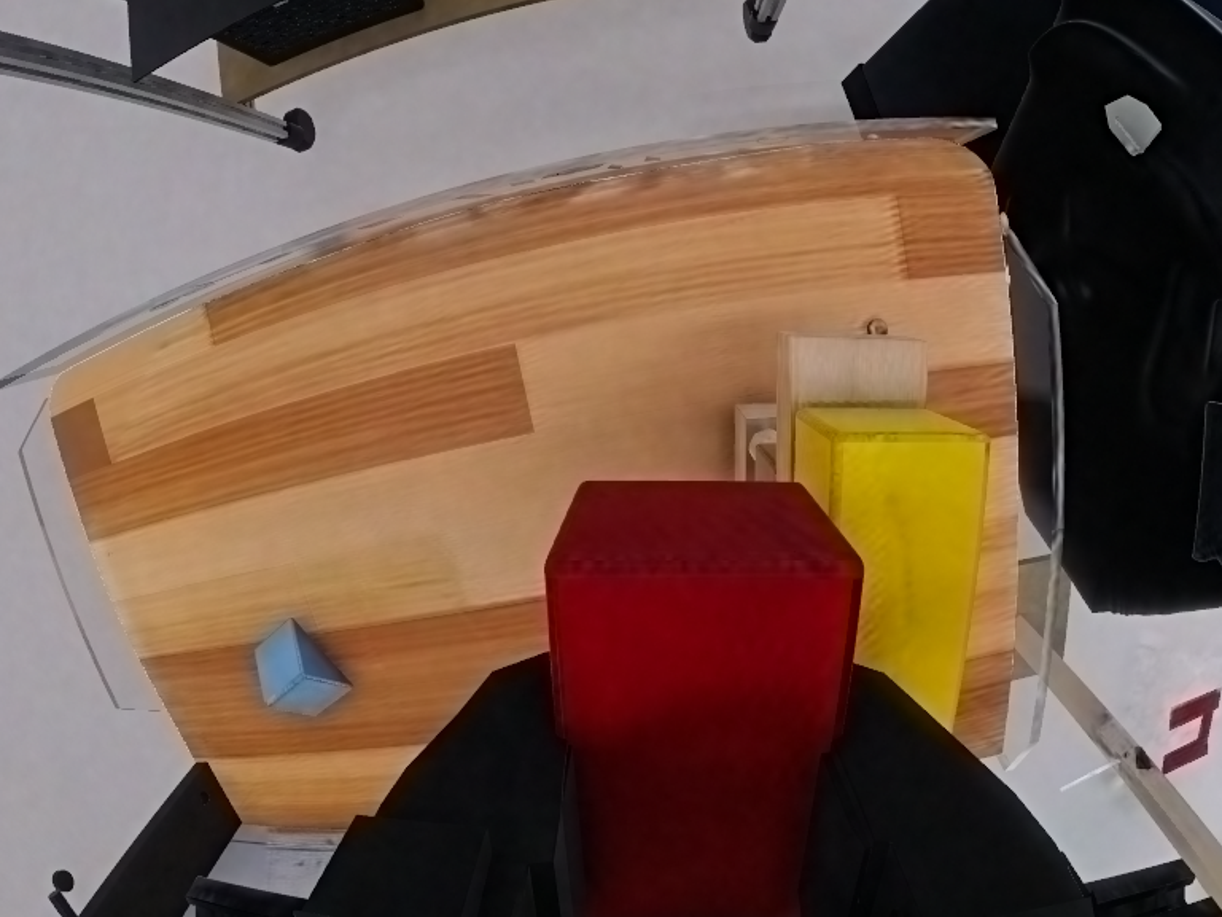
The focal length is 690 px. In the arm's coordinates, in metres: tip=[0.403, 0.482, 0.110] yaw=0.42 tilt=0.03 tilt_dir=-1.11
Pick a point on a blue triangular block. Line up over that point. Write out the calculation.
Blue triangular block: pixel (303, 669)
Where the gripper would land: (669, 455)
Offset right in the picture ~ -0.143 m
Offset up in the picture ~ -0.078 m
Picture right, in the arm's axes = (cos(yaw), sin(yaw)) = (cos(0.42), sin(0.42)) = (0.913, 0.408)
Picture up, in the arm's axes = (-sin(yaw), cos(yaw)) = (-0.408, 0.913)
Move = offset right * picture right + offset up * picture up = -0.143 * (0.913, 0.408) + (-0.078) * (-0.408, 0.913) = (-0.099, -0.130) m
New position = tip + move = (0.403, 0.482) + (-0.099, -0.130) = (0.304, 0.352) m
Distance to move = sqrt((-0.099)**2 + (-0.130)**2) = 0.163 m
Lined up already (within 0.02 m)? 0.163 >= 0.02, so no
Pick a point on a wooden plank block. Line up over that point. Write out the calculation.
Wooden plank block: pixel (802, 357)
Where the gripper would land: (669, 455)
Offset right in the picture ~ 0.024 m
Offset up in the picture ~ 0.043 m
Picture right, in the arm's axes = (cos(yaw), sin(yaw)) = (cos(0.42), sin(0.42)) = (0.913, 0.408)
Picture up, in the arm's axes = (-sin(yaw), cos(yaw)) = (-0.408, 0.913)
Move = offset right * picture right + offset up * picture up = 0.024 * (0.913, 0.408) + 0.043 * (-0.408, 0.913) = (0.004, 0.049) m
New position = tip + move = (0.403, 0.482) + (0.004, 0.049) = (0.407, 0.531) m
Distance to move = sqrt(0.004**2 + 0.049**2) = 0.049 m
Lined up already (within 0.02 m)? 0.049 >= 0.02, so no
